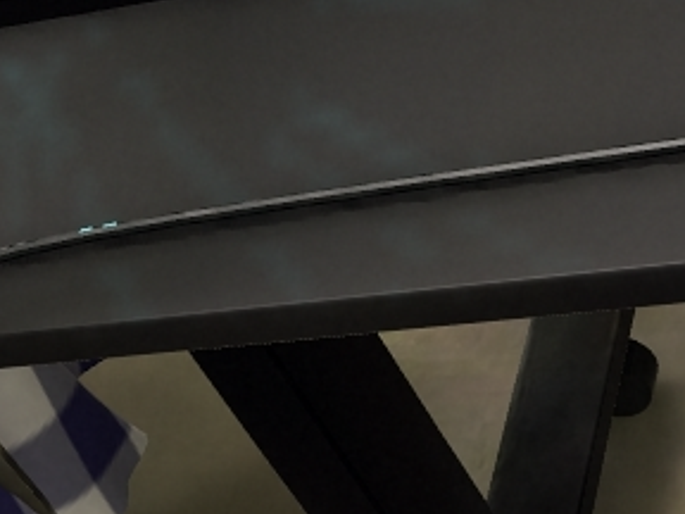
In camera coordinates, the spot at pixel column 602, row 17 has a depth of 62.6 cm.
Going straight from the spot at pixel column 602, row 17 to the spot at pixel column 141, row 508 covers 110.6 cm.
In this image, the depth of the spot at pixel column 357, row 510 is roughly 114.6 cm.
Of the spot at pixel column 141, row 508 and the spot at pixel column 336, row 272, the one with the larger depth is the spot at pixel column 141, row 508.
